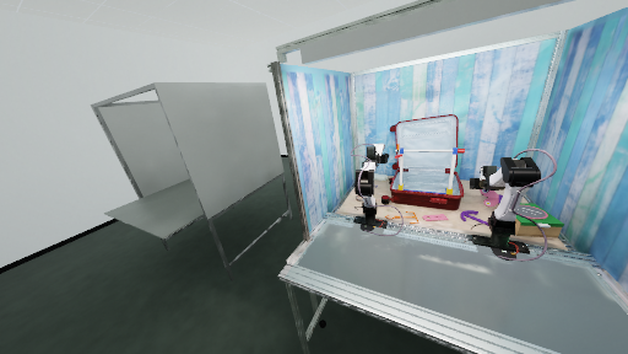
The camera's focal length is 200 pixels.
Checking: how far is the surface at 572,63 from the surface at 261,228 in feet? 9.7ft.
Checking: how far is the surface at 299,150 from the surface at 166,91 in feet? 3.4ft.
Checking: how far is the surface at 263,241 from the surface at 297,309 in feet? 4.7ft.
